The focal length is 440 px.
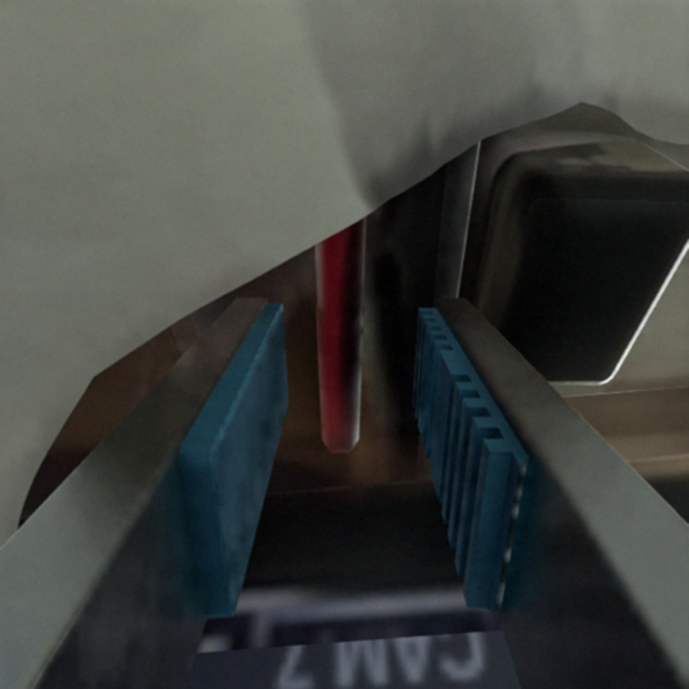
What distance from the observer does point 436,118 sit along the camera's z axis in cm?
6.0

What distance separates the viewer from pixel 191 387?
0.049 m

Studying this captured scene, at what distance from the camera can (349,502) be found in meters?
0.105

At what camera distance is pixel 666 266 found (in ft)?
0.318

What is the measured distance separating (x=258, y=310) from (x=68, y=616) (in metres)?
0.055

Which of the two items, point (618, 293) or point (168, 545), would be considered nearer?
point (168, 545)

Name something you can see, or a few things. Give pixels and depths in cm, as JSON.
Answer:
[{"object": "thin red strip", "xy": [347, 247], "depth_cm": 8.1}]

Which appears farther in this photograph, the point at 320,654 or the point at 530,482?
the point at 320,654

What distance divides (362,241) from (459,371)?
3.7 centimetres

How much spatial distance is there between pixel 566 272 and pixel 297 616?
0.091 m

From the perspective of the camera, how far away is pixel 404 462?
5.57 inches

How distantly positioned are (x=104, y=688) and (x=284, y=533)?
3.01 inches

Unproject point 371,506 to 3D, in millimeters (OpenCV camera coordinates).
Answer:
(6, 38, 103)

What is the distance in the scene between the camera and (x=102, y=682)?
2.7cm

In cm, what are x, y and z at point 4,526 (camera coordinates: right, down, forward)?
(-5.1, 2.8, 6.7)

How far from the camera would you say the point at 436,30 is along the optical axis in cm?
5.2

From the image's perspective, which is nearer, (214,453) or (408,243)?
(214,453)

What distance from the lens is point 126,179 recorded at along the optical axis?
0.049m
